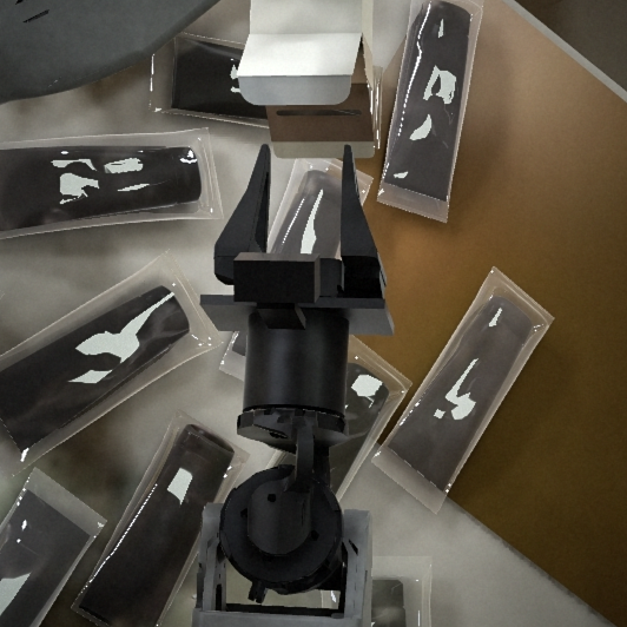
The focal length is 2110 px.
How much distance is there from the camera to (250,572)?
1.124 m

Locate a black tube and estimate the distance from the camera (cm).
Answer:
(176,500), 131.4 cm

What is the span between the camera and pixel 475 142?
1488mm

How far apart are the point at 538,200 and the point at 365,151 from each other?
0.959ft

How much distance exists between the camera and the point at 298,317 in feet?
3.647

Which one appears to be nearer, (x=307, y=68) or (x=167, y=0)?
(x=167, y=0)

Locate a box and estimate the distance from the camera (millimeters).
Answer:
(290, 66), 1136 millimeters

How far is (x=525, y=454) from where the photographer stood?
1465 millimetres

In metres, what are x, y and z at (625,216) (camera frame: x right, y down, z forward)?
(0.227, -0.071, 1.537)

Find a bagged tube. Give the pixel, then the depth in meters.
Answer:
[138,324], 1.320 meters

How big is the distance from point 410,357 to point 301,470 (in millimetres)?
327

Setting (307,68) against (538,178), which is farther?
(538,178)

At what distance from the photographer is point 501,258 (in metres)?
1.482

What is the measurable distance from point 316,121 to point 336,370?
0.520ft

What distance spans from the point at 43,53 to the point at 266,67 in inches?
9.08

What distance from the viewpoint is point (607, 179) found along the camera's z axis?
1.535m

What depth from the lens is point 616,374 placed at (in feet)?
4.957

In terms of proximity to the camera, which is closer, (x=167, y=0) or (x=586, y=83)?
(x=167, y=0)

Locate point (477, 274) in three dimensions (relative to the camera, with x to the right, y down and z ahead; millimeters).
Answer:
(115, -28, 1471)

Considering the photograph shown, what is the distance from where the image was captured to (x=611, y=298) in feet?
4.985
